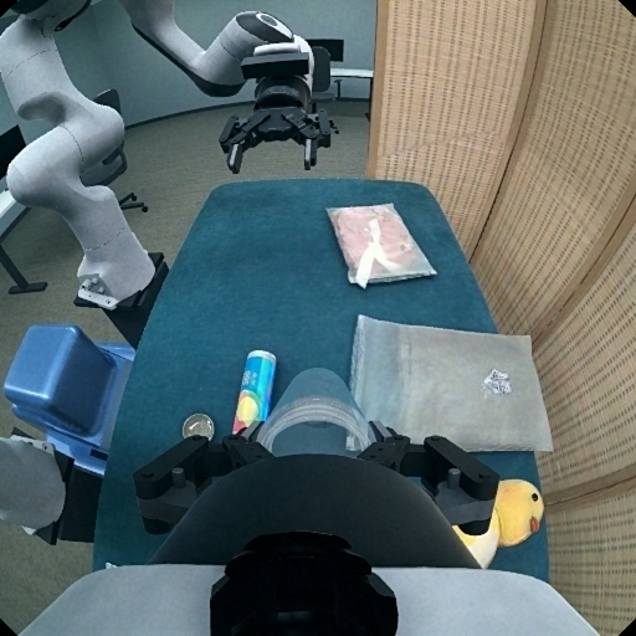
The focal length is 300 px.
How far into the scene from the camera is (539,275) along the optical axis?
2.417 ft

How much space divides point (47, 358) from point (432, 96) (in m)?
1.185

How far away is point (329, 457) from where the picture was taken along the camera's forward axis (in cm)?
6.3

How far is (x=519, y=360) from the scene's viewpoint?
45.5 cm

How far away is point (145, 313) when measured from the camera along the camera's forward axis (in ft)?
1.949

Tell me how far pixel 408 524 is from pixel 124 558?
0.498 meters

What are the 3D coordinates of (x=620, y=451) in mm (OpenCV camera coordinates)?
(670, 296, 376)

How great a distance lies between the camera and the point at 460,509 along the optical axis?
8.3 cm

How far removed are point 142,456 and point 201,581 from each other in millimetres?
489

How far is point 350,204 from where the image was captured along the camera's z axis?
2.570ft

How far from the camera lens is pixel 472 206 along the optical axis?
965 mm

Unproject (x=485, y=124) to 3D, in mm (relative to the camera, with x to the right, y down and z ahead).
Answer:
(528, -610, 713)

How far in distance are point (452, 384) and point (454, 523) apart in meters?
0.390

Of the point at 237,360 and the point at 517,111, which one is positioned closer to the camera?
the point at 237,360

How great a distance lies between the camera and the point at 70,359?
478 mm

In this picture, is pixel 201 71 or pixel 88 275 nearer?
pixel 201 71

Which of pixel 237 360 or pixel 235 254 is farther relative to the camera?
pixel 235 254

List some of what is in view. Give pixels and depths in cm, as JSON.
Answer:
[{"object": "frosted zip bag", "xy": [373, 261], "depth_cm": 60.3}]
